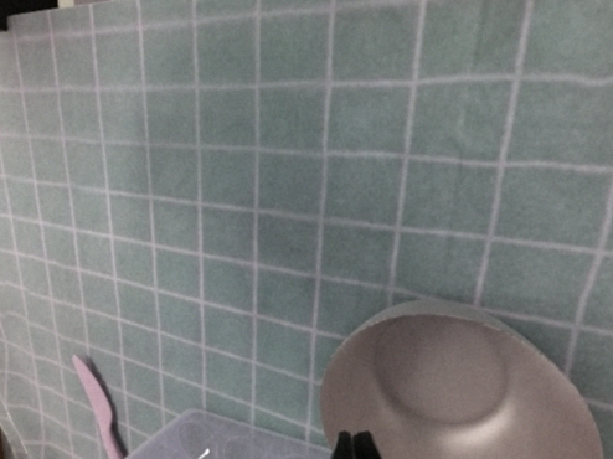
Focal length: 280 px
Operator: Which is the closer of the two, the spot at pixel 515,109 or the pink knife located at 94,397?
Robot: the spot at pixel 515,109
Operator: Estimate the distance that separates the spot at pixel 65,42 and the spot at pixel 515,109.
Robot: around 32.6 cm
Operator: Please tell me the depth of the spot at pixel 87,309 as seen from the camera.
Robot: around 29.8 cm
